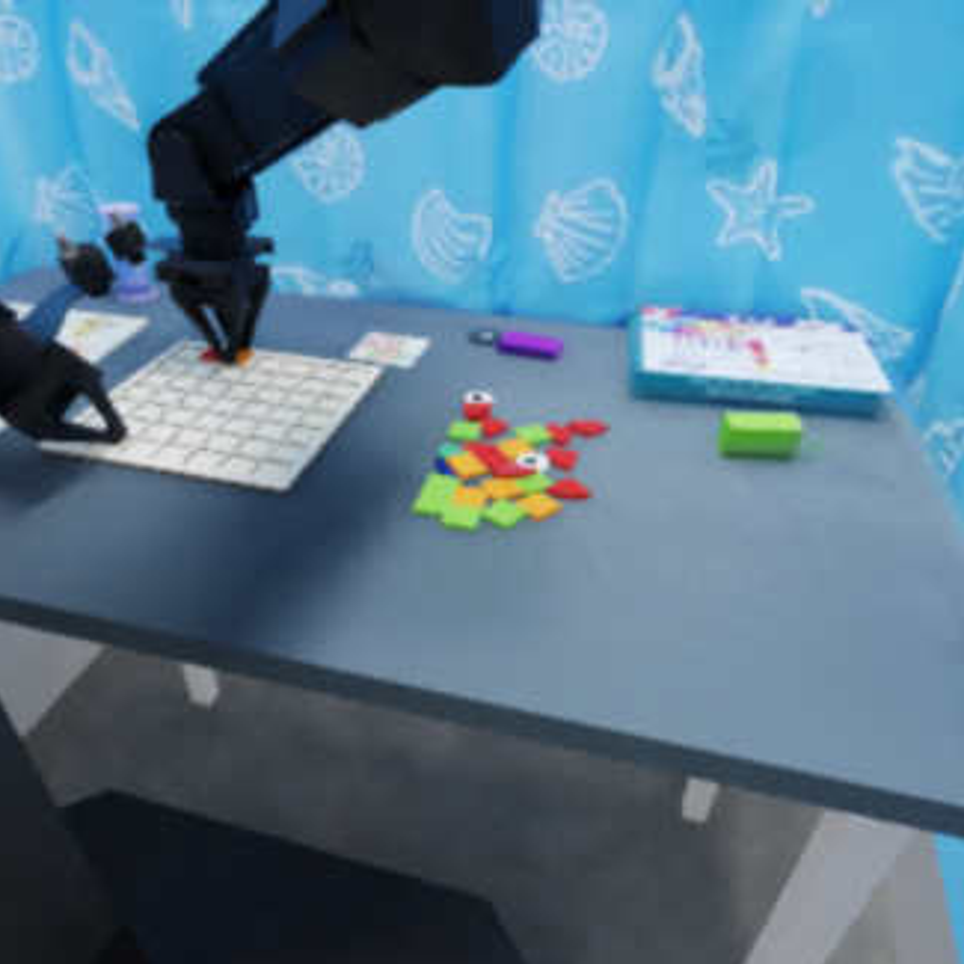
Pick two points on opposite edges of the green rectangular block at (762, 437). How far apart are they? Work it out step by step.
Physical size: about 6.5 cm
Endpoints: (717, 437), (800, 437)
Apparent size = 800 - 717 = 83 px
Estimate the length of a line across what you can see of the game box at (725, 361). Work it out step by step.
Physical size: about 22.8 cm
Endpoints: (629, 353), (883, 375)
Apparent size = sqrt((883 - 629)^2 + (375 - 353)^2) = 255 px
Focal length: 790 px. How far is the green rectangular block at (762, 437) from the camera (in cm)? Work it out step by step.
Depth = focal length * physical size / apparent size = 790 * 6.5 / 83 = 61.9 cm
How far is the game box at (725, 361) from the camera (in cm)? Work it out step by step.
Depth = focal length * physical size / apparent size = 790 * 22.8 / 255 = 70.6 cm
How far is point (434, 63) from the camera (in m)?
0.46
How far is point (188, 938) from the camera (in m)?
0.83
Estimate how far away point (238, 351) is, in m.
0.77
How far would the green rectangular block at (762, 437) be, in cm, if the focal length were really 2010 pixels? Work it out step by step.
Depth = focal length * physical size / apparent size = 2010 * 6.5 / 83 = 157.4 cm
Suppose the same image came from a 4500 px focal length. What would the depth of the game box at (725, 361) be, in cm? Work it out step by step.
Depth = focal length * physical size / apparent size = 4500 * 22.8 / 255 = 402.4 cm
